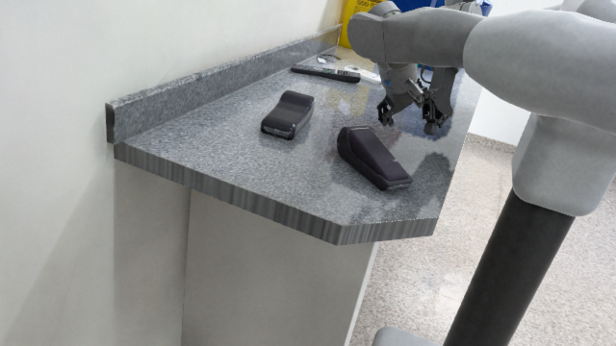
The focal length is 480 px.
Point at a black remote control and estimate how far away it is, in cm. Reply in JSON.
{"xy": [353, 76], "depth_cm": 139.5}
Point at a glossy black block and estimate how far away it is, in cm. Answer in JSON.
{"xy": [354, 149], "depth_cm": 91.1}
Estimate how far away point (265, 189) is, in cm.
78.9
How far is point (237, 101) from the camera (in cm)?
112.3
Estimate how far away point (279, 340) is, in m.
1.23
